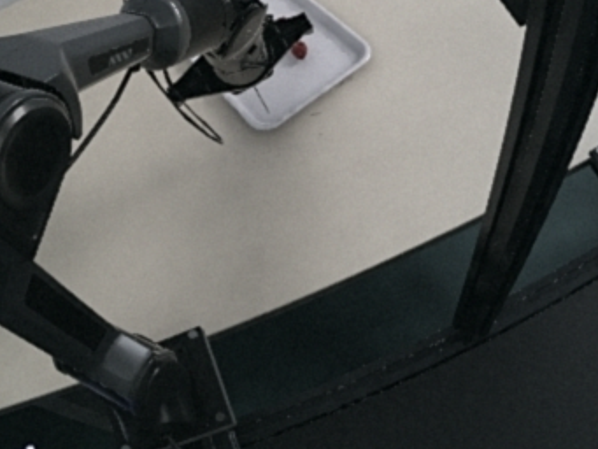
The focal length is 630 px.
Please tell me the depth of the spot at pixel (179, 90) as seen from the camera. About 61.8 cm.
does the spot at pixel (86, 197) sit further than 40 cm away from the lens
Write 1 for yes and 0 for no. 1
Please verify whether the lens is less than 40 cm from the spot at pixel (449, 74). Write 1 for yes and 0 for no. 0
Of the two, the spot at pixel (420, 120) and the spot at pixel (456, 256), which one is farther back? The spot at pixel (456, 256).
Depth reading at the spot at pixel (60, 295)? About 37.2 cm.
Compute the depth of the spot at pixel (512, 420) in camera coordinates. About 60.1 cm.
